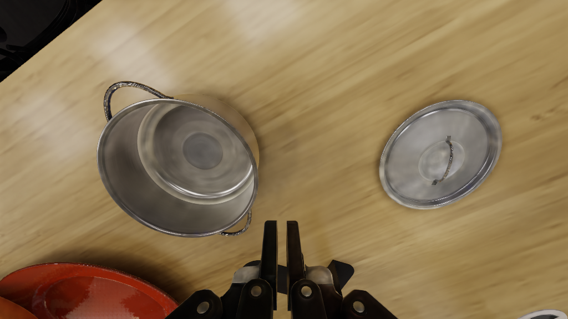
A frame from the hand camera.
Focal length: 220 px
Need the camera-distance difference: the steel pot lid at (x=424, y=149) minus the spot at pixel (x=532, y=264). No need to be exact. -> -8 cm
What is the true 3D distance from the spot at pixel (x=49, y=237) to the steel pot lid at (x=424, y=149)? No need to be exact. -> 43 cm
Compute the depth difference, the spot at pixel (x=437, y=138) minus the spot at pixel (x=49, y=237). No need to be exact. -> -5 cm
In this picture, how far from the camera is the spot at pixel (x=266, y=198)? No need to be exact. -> 25 cm
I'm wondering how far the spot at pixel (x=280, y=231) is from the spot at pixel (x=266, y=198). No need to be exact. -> 5 cm
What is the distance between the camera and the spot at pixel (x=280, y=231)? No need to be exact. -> 27 cm
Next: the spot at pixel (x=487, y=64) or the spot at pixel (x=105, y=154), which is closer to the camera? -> The spot at pixel (x=105, y=154)
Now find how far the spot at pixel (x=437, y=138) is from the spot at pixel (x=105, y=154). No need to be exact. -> 29 cm
